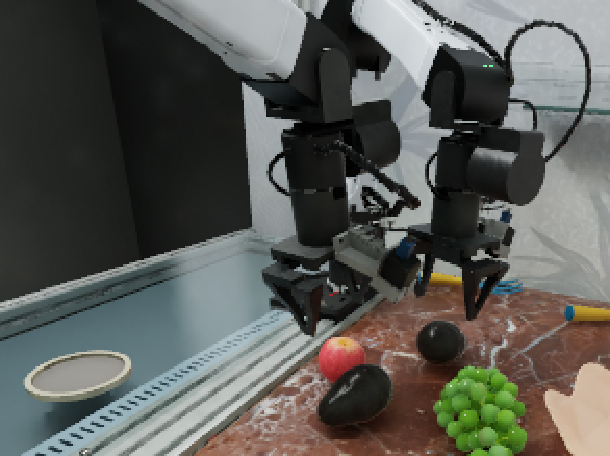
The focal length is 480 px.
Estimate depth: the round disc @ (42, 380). approximately 597 mm
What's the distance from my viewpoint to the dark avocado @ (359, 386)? approximately 475 mm
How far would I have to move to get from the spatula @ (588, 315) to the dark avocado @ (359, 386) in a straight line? approximately 492 mm
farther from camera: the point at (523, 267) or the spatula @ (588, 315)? the point at (523, 267)
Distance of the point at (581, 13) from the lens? approximately 848 mm
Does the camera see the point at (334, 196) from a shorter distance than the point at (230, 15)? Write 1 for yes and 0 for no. 0
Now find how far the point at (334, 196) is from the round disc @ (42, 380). approximately 397 mm
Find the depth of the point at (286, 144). approximately 478 mm
